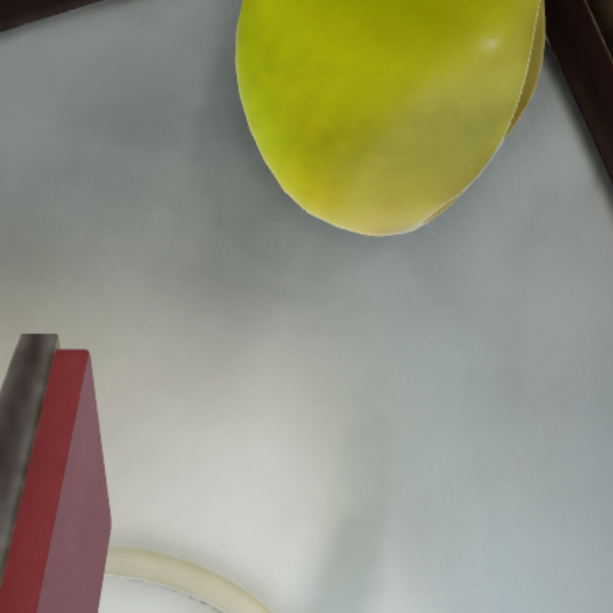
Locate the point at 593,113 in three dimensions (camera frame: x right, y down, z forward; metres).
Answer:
(0.047, -0.032, 0.231)

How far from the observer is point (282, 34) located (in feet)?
0.612

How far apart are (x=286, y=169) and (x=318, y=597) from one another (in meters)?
0.110

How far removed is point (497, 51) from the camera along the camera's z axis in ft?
0.582

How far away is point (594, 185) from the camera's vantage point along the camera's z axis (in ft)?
0.780

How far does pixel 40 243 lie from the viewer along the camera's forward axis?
0.243 meters

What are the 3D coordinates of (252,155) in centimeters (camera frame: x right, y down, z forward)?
(-0.9, -2.5, 23.6)

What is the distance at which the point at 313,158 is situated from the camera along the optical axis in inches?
7.52

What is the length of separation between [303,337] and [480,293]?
32mm

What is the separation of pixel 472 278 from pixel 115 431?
7.1 centimetres

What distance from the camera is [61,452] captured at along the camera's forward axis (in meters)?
0.117

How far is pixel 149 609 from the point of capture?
276 millimetres

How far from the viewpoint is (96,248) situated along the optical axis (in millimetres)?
244

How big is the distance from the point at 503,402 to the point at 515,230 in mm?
34

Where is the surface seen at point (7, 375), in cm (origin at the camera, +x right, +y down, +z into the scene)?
(-2.6, 0.6, 12.4)

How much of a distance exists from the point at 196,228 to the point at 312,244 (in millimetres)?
20

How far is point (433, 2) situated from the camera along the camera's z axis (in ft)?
0.586
